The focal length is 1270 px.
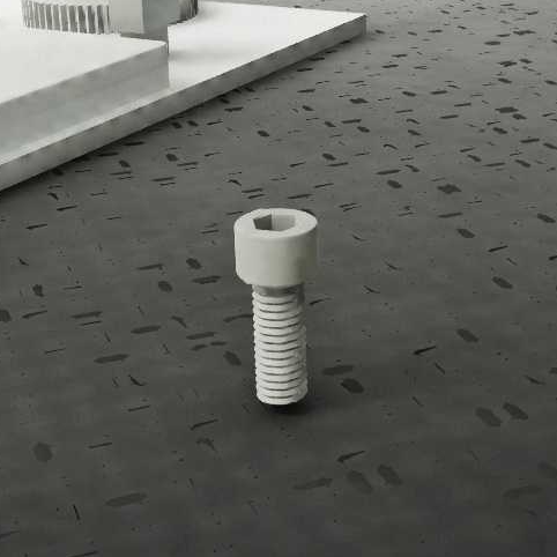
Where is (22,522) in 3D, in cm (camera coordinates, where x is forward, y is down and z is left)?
(17.3, 3.3, 3.4)

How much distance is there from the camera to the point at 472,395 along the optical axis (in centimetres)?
20.2

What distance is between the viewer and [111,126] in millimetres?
323

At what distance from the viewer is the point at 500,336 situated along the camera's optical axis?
22.1cm

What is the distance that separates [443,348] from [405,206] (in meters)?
0.070

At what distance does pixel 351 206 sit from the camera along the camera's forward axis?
28.2 cm

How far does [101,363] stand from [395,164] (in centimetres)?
11.7

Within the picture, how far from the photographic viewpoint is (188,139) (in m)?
0.330

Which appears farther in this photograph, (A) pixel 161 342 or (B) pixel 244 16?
(B) pixel 244 16

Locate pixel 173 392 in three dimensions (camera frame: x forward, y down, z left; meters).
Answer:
(0.205, 0.018, 0.017)

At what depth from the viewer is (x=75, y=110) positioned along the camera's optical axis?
1.026 ft

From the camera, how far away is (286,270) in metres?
0.185

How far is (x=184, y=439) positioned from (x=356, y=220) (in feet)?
0.312

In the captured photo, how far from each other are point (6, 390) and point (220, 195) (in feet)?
0.317

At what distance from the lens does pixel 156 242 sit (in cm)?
26.6

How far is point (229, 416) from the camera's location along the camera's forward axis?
0.198 m

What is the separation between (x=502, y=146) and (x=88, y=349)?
14.0 cm

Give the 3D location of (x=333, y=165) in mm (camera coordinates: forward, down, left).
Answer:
(308, -27, -13)
